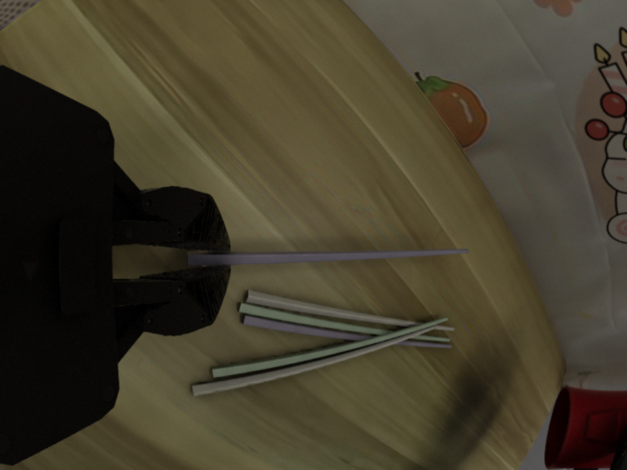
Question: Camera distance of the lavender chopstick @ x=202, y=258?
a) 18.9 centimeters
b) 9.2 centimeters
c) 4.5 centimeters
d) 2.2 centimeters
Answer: a)

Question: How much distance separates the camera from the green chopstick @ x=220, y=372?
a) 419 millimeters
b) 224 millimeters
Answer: b)

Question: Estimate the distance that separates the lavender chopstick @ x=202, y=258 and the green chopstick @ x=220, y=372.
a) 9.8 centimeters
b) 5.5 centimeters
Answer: a)

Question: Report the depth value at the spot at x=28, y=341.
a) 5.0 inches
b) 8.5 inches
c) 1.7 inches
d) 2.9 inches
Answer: c)

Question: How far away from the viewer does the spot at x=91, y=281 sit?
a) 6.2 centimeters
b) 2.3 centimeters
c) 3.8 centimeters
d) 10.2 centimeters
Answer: a)

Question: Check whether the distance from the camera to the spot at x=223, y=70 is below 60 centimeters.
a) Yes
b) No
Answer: a)

